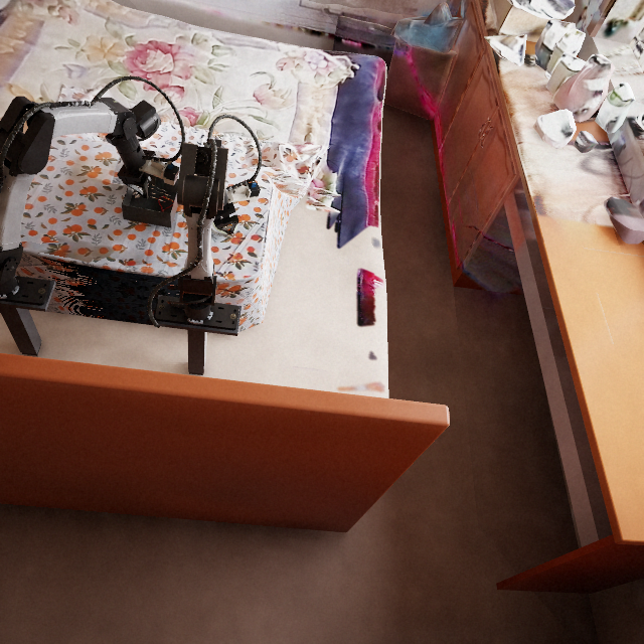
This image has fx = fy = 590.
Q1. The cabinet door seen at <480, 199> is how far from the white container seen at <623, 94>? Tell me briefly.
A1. Roughly 0.63 m in a straight line.

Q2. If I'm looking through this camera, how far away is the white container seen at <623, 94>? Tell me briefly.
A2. The depth is 2.10 m.

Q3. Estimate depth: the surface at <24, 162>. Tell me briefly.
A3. 1.17 m from the camera.

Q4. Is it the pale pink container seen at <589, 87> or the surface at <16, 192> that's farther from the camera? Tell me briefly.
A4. The pale pink container seen at <589, 87> lies farther out.

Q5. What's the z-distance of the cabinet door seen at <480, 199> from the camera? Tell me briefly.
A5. Roughly 2.47 m from the viewpoint.

